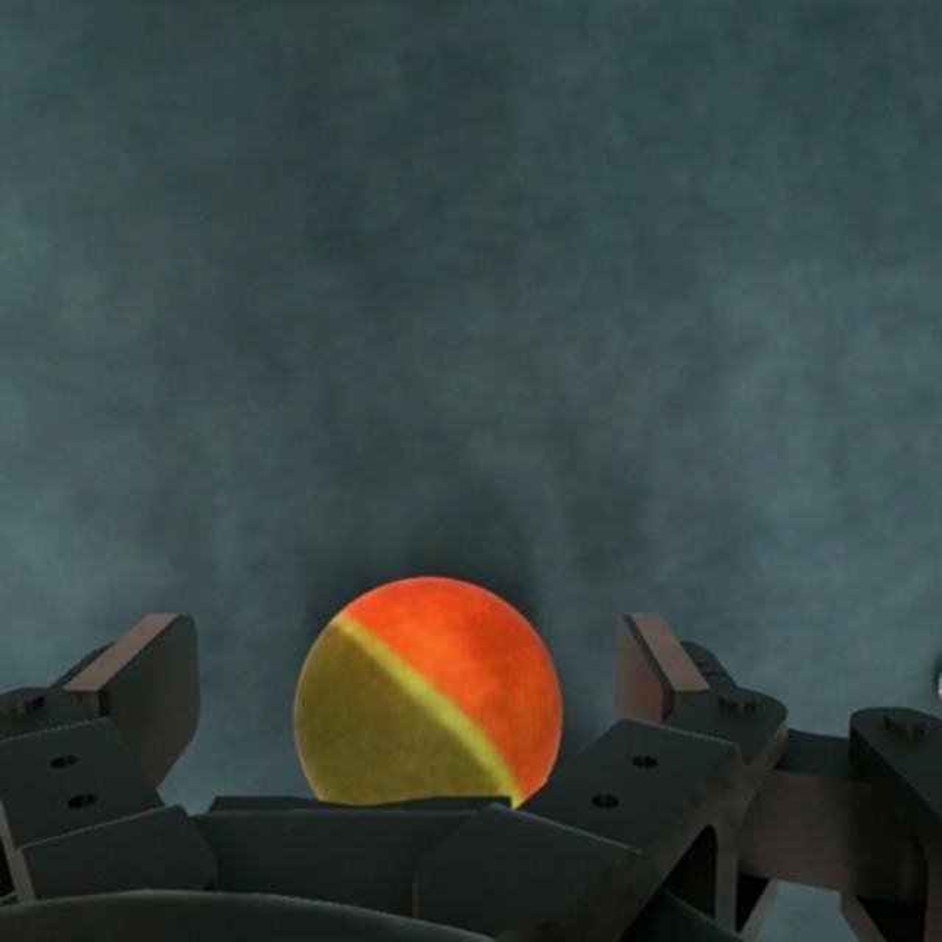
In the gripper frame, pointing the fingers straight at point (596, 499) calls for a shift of 37 millimetres right and 25 millimetres up.
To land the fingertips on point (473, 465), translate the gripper 12 millimetres right, 32 millimetres up and 26 millimetres forward.
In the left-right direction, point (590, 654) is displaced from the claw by 36 millimetres right.
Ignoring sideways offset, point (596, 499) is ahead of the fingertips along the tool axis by 26 millimetres.
